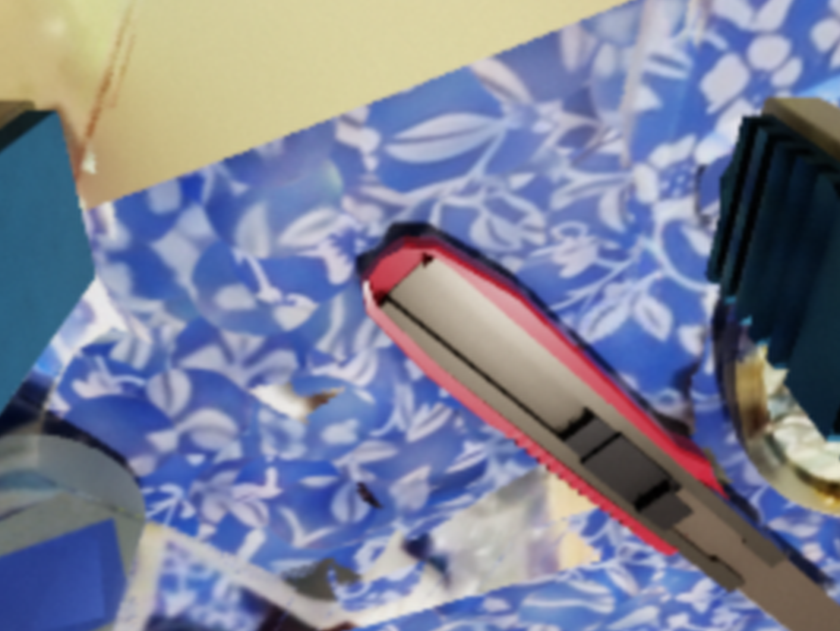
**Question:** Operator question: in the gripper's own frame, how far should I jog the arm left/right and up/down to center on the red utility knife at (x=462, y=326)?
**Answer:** 1.7 centimetres right; 7.0 centimetres down

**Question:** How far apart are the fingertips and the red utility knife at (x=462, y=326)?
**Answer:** 10.4 centimetres

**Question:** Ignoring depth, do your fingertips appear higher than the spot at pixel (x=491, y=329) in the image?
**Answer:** yes

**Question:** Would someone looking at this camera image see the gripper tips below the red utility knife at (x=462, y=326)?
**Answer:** no

